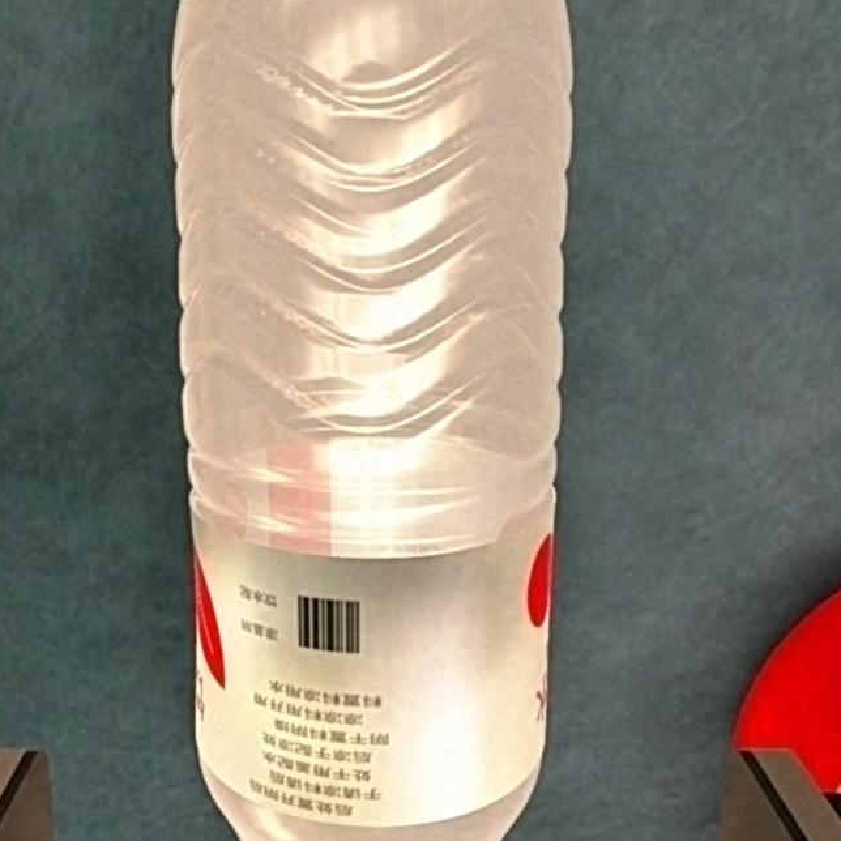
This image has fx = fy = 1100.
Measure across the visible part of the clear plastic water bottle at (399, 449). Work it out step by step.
Actual size ≈ 6.3 cm
Endpoints: (190, 445), (556, 452)
Apparent size = √((556 − 190)² + (452 − 445)²) = 366 px
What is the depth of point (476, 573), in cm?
18.0
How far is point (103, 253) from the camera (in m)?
0.23
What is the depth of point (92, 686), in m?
0.25
